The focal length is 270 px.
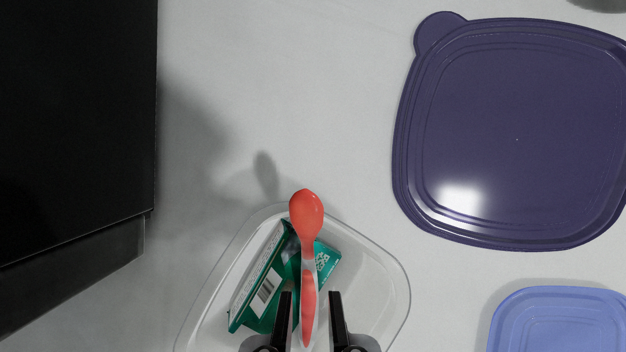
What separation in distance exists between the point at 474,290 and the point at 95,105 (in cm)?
30.4

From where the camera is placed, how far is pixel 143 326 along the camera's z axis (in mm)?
253

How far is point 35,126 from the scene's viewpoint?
5.23 inches

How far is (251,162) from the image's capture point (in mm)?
229

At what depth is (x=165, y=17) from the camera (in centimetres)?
22.2

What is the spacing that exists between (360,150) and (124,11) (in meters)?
0.189

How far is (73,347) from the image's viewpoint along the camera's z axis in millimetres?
261

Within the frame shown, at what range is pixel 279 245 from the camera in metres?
0.203

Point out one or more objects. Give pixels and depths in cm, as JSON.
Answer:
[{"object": "flat purple slab", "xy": [476, 191], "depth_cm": 21.3}, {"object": "spoon", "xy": [310, 210], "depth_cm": 15.2}]

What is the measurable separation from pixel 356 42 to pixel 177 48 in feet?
0.476

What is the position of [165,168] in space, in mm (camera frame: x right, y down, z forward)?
(-127, -6, 235)

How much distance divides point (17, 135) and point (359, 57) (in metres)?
0.206

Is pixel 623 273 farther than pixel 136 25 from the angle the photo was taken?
Yes

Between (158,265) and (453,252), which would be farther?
(158,265)

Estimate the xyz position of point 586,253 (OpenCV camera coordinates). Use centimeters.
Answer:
(21.6, 6.1, 21.7)

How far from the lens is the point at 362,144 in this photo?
221mm

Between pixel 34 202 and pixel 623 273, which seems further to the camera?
pixel 623 273

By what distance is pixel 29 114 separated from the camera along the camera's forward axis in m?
0.129
